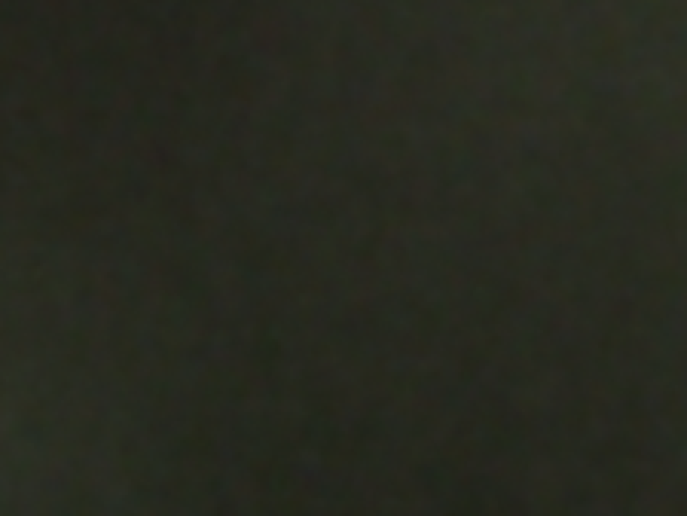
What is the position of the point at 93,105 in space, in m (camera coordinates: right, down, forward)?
(-0.032, -0.020, 0.180)

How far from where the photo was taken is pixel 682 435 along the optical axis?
17.4cm

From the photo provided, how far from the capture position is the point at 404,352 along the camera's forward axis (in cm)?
17.6

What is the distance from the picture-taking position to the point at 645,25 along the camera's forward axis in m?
0.178

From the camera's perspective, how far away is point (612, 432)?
0.174 metres

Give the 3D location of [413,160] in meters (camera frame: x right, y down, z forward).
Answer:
(0.009, -0.013, 0.178)

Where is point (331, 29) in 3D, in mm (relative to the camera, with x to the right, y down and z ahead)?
(-1, -30, 180)

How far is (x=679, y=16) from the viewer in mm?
178

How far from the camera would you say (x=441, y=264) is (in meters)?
0.177

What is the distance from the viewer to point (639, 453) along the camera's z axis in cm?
17.4

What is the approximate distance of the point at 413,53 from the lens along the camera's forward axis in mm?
179

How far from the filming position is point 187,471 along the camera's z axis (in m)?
0.176
